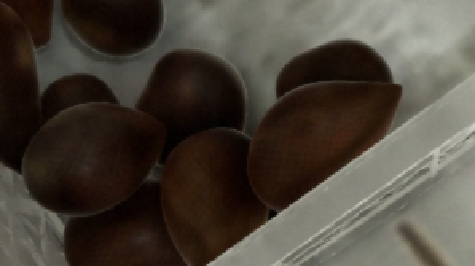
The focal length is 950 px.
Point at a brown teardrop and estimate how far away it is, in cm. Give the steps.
Location: (121, 147)
Opposite edges: (41, 206), (138, 109)
Apparent size = sqrt((138 - 41)**2 + (206 - 109)**2) = 137 px
True size ~ 5.9 cm
Depth = focal length * true size / apparent size = 950 * 5.9 / 137 = 40.9 cm
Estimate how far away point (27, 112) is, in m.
0.411
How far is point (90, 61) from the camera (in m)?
0.470
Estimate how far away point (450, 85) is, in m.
0.435
